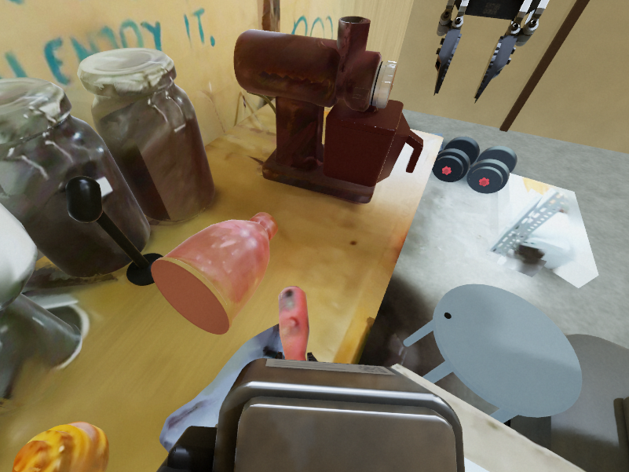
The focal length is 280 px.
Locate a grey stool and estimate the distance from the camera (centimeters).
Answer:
(513, 370), 63.9 centimeters

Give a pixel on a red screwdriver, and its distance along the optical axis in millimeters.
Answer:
(293,325), 185 millimeters

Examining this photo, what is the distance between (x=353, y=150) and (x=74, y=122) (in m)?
0.346

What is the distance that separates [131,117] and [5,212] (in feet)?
0.505

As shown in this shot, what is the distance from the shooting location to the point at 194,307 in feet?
1.044

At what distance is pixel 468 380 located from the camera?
621 mm

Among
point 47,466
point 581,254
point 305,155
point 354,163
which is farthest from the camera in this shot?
point 581,254

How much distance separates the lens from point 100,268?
32.6cm

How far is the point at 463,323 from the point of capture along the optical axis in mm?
702

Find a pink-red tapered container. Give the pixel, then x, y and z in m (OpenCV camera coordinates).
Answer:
(216, 294), at (-0.091, 0.052, 0.244)

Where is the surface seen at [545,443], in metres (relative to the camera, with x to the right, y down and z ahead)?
(0.544, 0.495, 0.724)

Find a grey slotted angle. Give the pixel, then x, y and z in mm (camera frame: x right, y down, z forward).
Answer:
(519,216), at (903, -90, 1340)

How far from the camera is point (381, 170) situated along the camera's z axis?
44.4cm

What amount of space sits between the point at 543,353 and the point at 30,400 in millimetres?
890

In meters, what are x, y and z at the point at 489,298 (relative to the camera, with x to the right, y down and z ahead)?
(0.438, 0.157, 0.755)

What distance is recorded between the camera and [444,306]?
2.384 feet

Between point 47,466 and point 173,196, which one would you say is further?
point 173,196

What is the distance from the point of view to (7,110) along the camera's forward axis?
0.205 metres

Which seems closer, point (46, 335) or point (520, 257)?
point (46, 335)

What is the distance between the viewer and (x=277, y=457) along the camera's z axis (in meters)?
0.041

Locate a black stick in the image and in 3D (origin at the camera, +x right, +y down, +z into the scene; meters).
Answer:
(91, 207), at (-0.212, -0.027, 0.242)

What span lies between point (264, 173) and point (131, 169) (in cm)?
21.6
